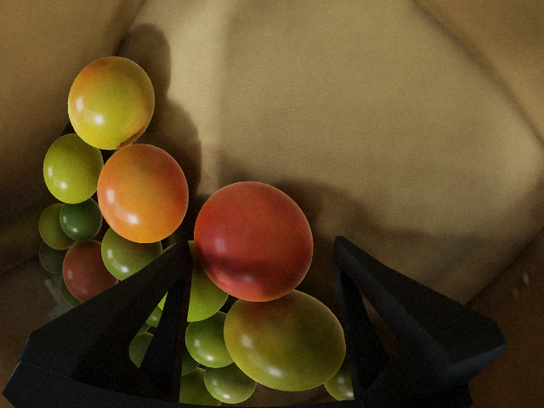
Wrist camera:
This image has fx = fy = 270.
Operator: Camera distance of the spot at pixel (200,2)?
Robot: about 4.5 in
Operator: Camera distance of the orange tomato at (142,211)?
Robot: about 4.3 in
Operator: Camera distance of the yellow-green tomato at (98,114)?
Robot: about 3.9 in
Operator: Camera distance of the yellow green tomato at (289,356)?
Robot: about 4.0 in
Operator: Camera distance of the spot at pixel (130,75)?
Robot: about 4.1 in
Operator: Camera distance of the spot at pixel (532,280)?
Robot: about 3.5 in
